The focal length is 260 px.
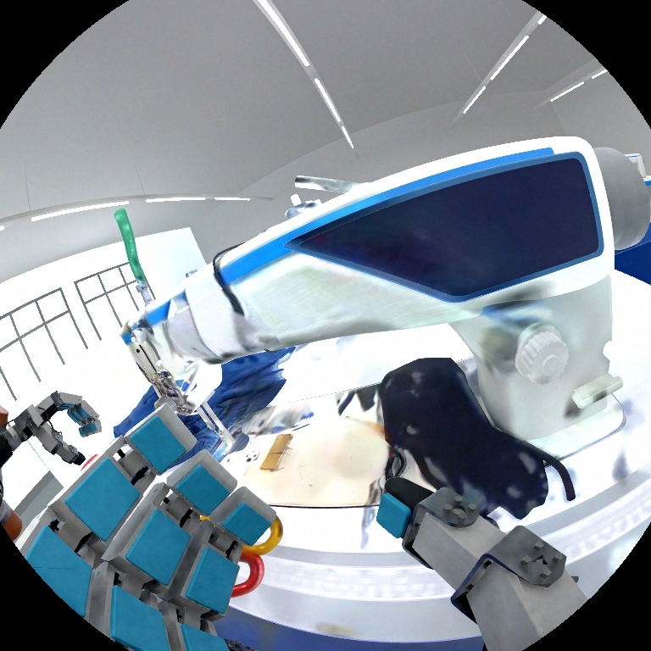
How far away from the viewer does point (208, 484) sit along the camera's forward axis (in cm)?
10.2

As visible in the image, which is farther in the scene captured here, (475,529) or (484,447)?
(484,447)

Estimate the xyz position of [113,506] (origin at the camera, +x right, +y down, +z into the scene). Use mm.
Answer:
(-85, 73, 62)

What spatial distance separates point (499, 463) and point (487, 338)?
0.103 m

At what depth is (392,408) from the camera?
0.269 meters

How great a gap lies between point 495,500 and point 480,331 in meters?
0.122

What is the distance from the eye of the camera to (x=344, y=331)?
169mm

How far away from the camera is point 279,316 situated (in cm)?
17.4

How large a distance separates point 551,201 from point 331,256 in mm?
133

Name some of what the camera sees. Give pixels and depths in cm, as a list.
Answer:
- reverse lever (587, 390): 11.4 cm
- white sewing machine (463, 245): 12.0 cm
- white dial (532, 350): 12.0 cm

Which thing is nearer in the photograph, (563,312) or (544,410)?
(563,312)

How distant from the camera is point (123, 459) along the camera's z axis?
8.6cm

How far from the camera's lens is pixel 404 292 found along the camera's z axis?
144 millimetres

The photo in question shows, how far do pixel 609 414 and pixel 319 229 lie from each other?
27.4 centimetres

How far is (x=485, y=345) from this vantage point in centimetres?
14.8

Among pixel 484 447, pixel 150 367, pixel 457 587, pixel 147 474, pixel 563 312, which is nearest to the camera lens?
pixel 457 587

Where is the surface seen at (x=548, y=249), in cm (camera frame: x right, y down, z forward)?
(12.6, -4.3, 10.6)

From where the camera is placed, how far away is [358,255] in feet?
0.445
